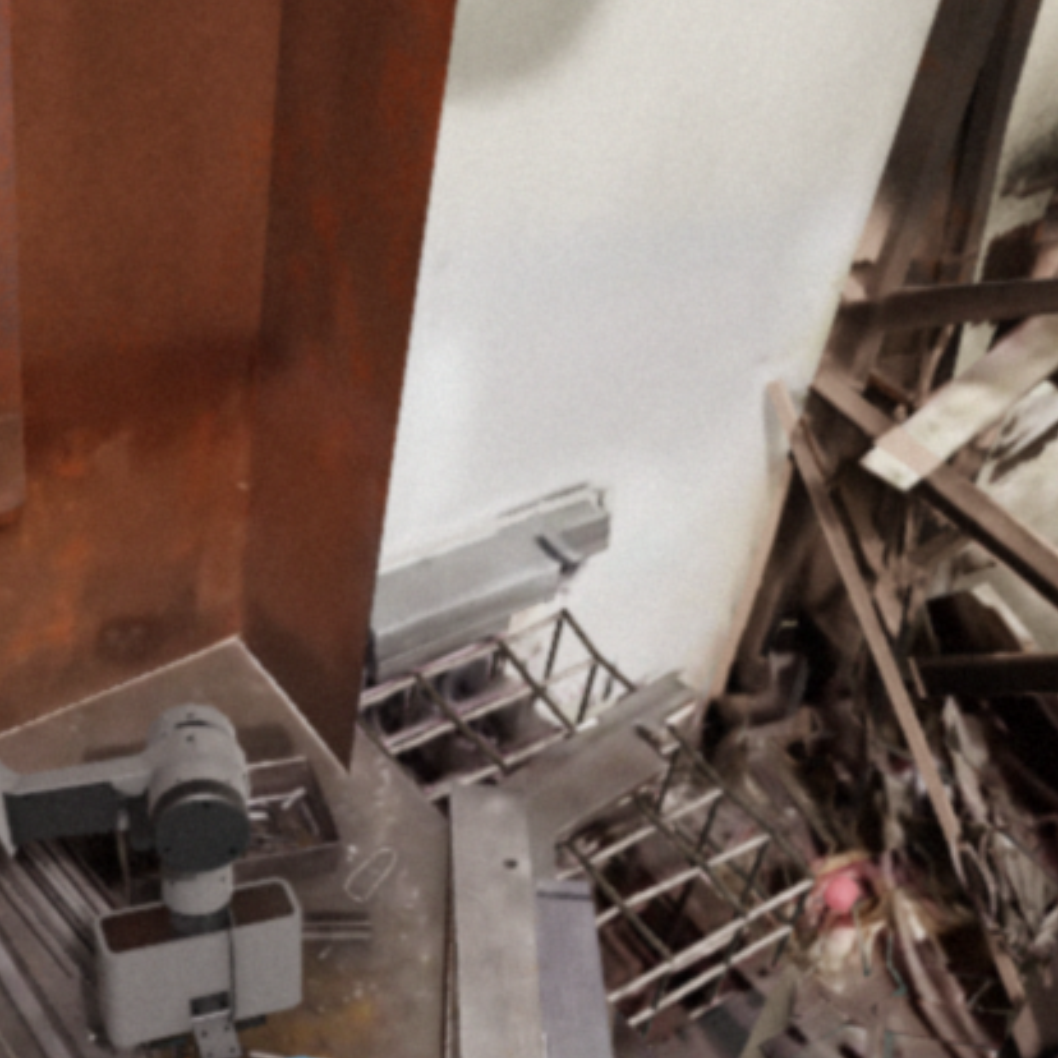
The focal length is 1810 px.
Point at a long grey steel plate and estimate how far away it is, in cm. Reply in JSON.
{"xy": [491, 987], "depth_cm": 146.7}
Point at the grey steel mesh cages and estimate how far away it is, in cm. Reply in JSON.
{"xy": [696, 870], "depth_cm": 176.9}
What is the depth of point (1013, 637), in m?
2.56
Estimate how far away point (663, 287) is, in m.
1.95
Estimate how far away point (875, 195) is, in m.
2.03
